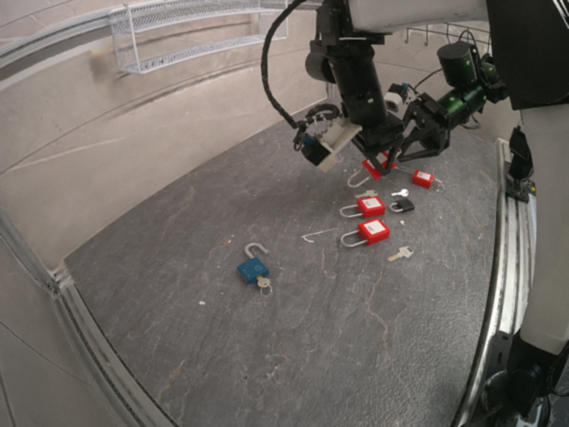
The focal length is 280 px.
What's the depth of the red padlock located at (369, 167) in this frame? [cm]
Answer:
roughly 44.3 cm
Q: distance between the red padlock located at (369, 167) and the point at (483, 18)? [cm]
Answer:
roughly 30.8 cm
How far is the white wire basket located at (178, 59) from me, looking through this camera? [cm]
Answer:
roughly 45.7 cm
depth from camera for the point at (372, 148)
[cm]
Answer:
roughly 37.4 cm
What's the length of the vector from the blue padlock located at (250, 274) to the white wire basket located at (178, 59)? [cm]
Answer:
roughly 42.6 cm
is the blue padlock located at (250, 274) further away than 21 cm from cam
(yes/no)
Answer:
yes
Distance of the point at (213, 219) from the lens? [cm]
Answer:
roughly 53.3 cm
